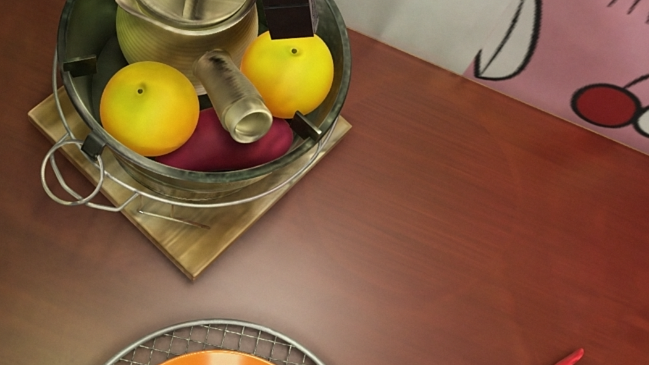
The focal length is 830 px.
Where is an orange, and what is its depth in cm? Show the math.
Pixel: (129, 114)
Endpoints: (109, 81), (192, 134)
Size in pixels = sqrt((192 - 109)^2 + (134 - 81)^2) = 98 px
Actual size ≈ 7.3 cm
Distance from the camera = focal length * actual size / size in pixels = 830 * 7.3 / 98 = 61.8 cm
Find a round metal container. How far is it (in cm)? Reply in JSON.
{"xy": [99, 60], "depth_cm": 71.7}
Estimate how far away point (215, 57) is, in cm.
63.5
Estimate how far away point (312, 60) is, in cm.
64.7
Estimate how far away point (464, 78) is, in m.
0.872
